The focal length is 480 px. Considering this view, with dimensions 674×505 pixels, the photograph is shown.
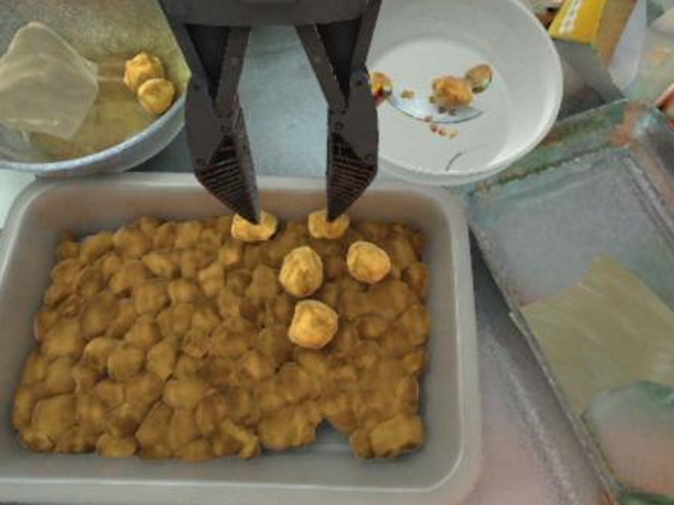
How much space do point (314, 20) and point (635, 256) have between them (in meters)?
0.31

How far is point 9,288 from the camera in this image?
12.08 inches

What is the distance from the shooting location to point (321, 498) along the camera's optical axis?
26.1 centimetres

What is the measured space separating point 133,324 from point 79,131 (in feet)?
0.61

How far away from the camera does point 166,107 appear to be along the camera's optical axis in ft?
1.31

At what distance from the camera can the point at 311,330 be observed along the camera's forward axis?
11.81 inches

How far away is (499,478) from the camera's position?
307mm

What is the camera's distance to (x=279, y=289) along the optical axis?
0.33 metres

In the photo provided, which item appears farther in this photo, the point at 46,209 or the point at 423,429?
the point at 46,209

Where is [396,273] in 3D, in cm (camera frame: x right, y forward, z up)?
(4.2, 33.5, -1.4)

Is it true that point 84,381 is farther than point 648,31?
No

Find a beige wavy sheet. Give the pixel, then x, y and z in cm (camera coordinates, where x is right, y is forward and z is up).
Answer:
(35,69), at (-20.7, 32.3, 12.6)

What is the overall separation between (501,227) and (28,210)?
33.9cm

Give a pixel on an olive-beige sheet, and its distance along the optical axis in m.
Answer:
(601, 339), 0.327 m

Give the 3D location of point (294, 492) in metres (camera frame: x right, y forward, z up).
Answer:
(-0.023, 0.262, -0.130)

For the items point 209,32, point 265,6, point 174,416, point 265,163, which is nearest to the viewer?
point 265,6

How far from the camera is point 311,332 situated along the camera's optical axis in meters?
0.30

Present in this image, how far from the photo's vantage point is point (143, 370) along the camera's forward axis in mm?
315
